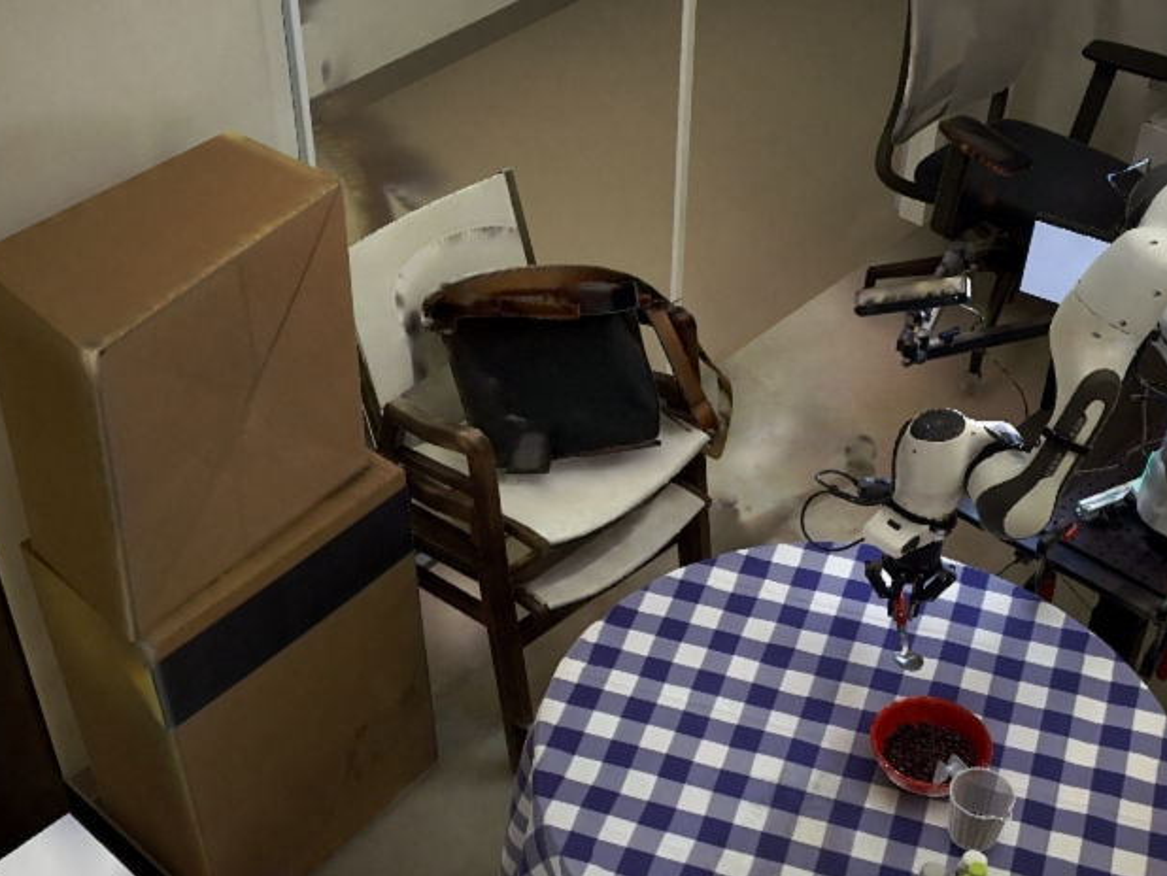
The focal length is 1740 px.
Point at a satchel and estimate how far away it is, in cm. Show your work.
Location: (524, 335)
Edge pixels: (569, 264), (585, 458)
Size in the image = √((585 − 569)² + (458 − 264)²) = 195 px
True size ≈ 35.1 cm
Depth = focal length × true size ÷ size in the image = 1740 × 35.1 ÷ 195 = 313.2 cm
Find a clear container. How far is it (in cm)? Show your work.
Location: (986, 788)
Edge pixels: (953, 841), (984, 768)
Size in the image = √((984 − 953)² + (841 − 768)²) = 79 px
True size ≈ 10.6 cm
Depth = focal length × true size ÷ size in the image = 1740 × 10.6 ÷ 79 = 233.5 cm
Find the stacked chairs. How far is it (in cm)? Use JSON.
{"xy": [605, 563], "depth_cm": 322.5}
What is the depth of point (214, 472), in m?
2.600
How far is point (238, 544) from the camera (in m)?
2.734
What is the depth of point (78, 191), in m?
2.671
